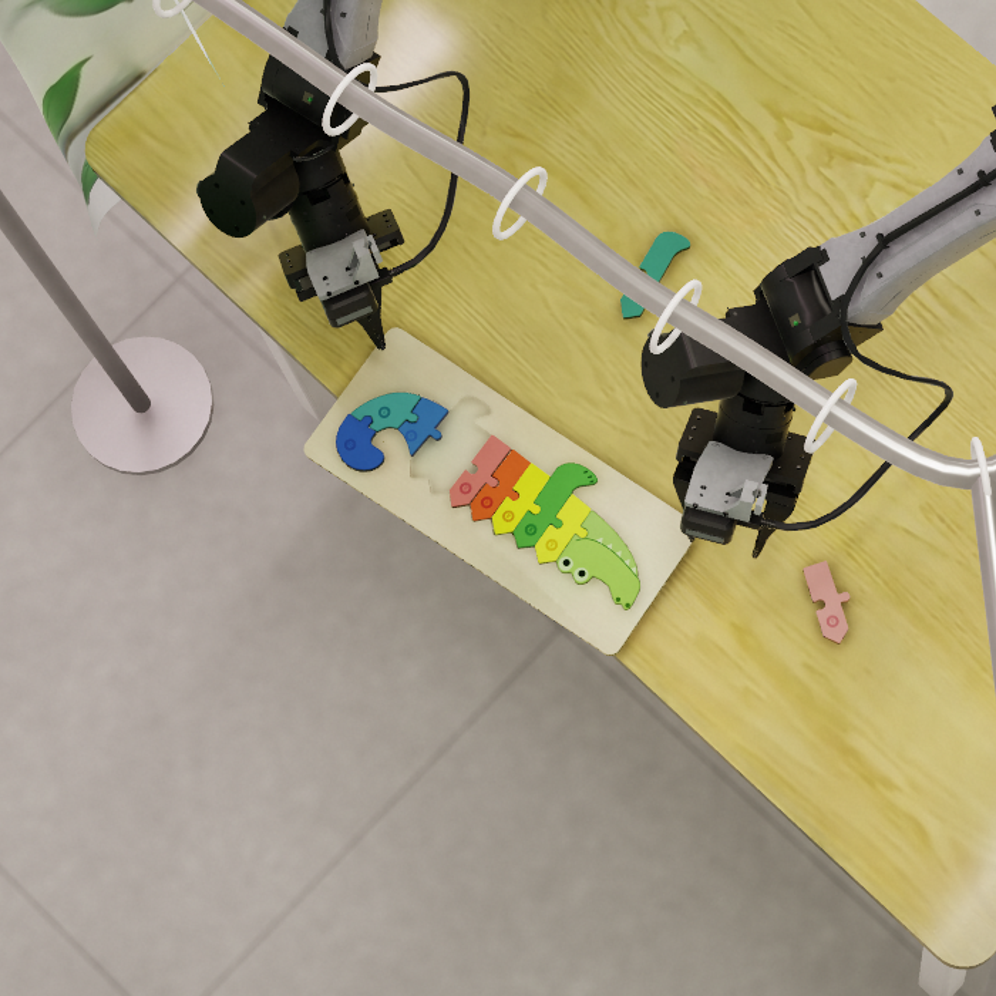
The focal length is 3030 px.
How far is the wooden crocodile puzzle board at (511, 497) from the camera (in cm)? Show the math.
Real size ≈ 32.5 cm
Endpoints: (345, 387), (658, 594)
Apparent size = √((658 − 345)² + (594 − 387)²) = 375 px
Depth = focal length × real size ÷ apparent size = 3030 × 32.5 ÷ 375 = 262.6 cm
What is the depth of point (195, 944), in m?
3.221
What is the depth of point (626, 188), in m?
2.620
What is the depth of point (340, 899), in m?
3.222
